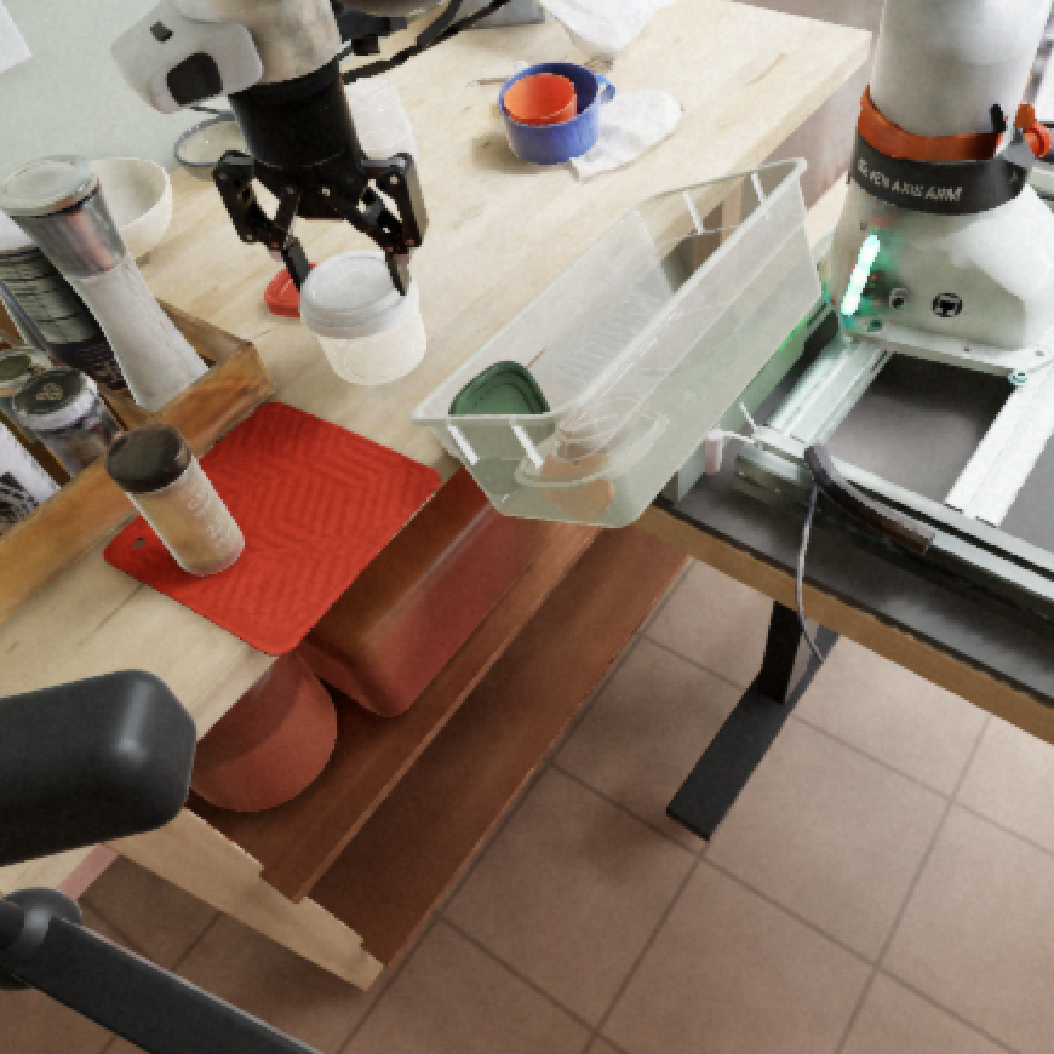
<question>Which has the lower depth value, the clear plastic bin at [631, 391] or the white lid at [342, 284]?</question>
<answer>The clear plastic bin.</answer>
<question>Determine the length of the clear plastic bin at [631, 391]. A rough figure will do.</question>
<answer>Roughly 34 centimeters.</answer>
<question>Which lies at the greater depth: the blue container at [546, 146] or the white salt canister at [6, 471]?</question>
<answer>The blue container.</answer>
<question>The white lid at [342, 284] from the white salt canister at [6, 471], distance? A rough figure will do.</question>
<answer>Roughly 27 centimeters.</answer>
